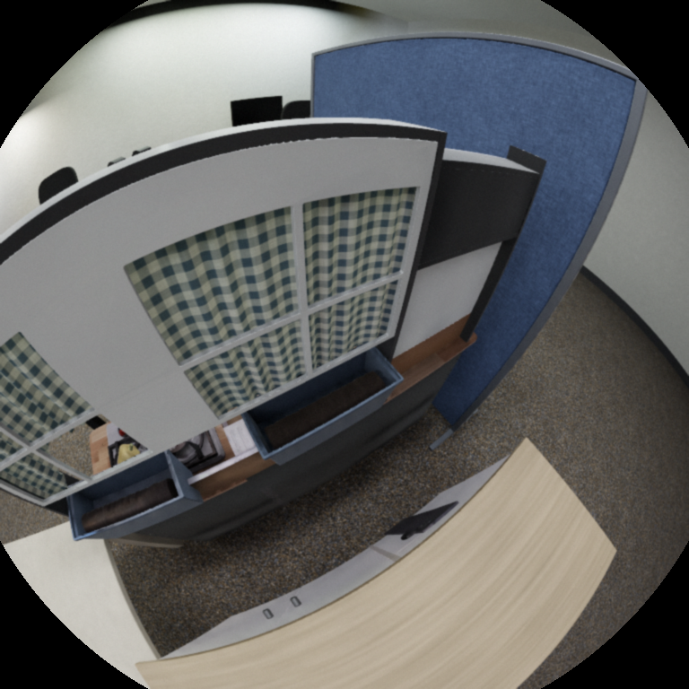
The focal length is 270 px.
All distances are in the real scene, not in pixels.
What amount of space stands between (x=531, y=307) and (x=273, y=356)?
634 millimetres

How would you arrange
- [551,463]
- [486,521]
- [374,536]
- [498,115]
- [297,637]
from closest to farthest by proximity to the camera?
[297,637] → [486,521] → [498,115] → [374,536] → [551,463]

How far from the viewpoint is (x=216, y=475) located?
39.9cm

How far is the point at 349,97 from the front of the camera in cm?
72.0

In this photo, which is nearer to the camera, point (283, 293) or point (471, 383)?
point (283, 293)

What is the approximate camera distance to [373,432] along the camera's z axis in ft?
2.59

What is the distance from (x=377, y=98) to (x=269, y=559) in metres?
1.62

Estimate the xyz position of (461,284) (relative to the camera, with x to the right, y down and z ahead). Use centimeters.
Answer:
(24.0, -12.2, 51.7)

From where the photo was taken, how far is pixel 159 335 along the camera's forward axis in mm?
186

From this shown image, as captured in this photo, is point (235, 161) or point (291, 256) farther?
point (291, 256)

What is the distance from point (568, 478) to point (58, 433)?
1679 mm

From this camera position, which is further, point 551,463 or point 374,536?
point 551,463

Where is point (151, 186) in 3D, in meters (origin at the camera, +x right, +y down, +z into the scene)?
(-0.114, -0.094, 0.114)

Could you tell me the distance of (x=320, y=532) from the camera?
82.2 centimetres

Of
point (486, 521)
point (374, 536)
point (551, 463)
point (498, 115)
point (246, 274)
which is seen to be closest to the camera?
point (246, 274)

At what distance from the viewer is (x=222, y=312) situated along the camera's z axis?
0.23 metres

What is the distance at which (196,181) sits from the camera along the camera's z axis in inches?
5.14

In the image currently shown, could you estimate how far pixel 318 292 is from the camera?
0.29 meters

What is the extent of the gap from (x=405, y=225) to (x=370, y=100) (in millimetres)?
790

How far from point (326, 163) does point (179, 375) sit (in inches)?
8.78

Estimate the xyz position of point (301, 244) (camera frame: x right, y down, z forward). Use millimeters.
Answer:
(-35, -83, 214)

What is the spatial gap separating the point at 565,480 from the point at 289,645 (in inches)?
53.48

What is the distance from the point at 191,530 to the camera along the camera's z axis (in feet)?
1.83
